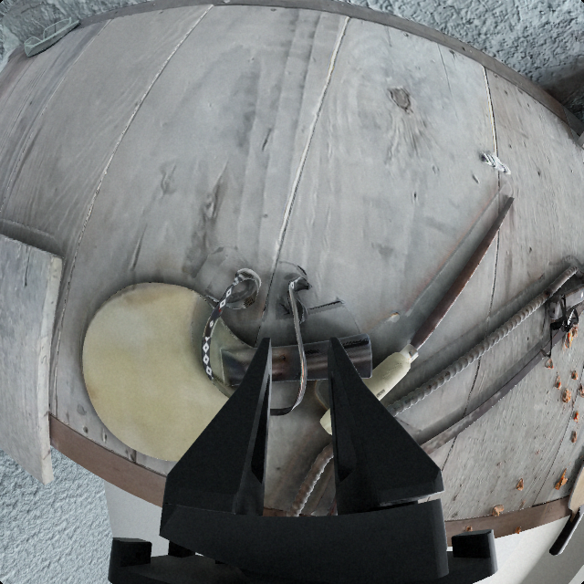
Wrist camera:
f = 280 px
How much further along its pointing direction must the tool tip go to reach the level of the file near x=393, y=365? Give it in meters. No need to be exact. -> Along the gripper's pointing direction, the file near x=393, y=365 lies ahead of the fingertips by 0.03 meters.
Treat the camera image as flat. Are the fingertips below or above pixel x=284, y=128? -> The fingertips appear below pixel x=284, y=128 in the camera image.
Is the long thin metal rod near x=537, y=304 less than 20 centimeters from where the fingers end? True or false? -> false
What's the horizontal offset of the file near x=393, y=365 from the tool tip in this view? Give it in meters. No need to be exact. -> The side offset from the fingertips to the file near x=393, y=365 works out to 0.07 meters right.
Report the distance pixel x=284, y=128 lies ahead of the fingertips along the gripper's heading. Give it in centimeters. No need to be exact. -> Projected onto the approach axis, the distance from the fingertips to pixel x=284, y=128 comes to 20 centimeters.
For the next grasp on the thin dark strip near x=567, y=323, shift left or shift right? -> With the gripper as reference, the thin dark strip near x=567, y=323 sits to the right.
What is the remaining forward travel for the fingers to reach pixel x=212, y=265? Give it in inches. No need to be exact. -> Counting only the direction the gripper points, pixel x=212, y=265 is ahead of the jaw tips by 4 inches.
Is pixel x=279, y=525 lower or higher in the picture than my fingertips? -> Pixel x=279, y=525 is lower in the picture.
